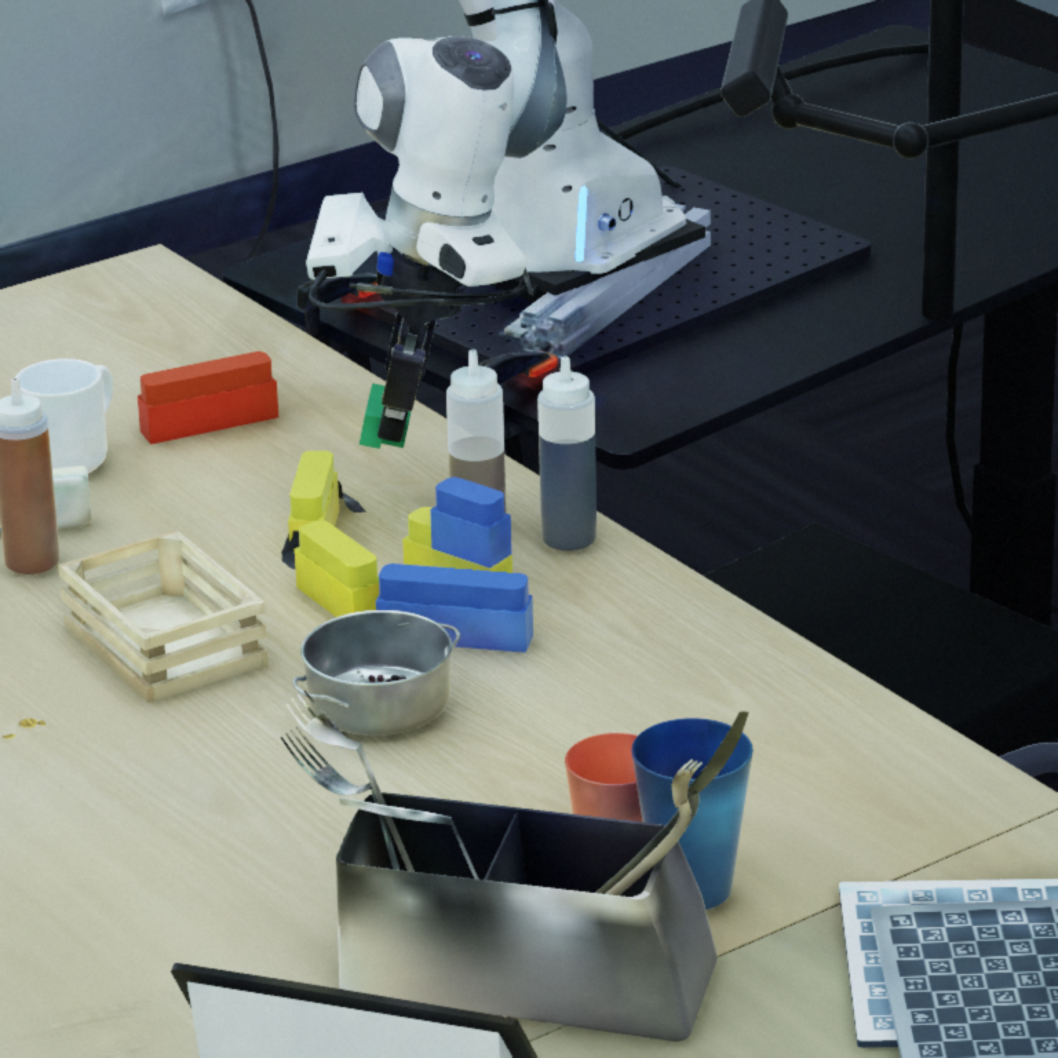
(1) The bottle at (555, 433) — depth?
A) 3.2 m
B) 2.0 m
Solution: A
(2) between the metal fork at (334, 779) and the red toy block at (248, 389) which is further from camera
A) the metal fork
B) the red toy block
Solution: B
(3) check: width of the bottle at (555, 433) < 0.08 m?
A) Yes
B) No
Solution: A
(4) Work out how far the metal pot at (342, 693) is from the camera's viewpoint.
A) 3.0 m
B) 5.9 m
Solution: A
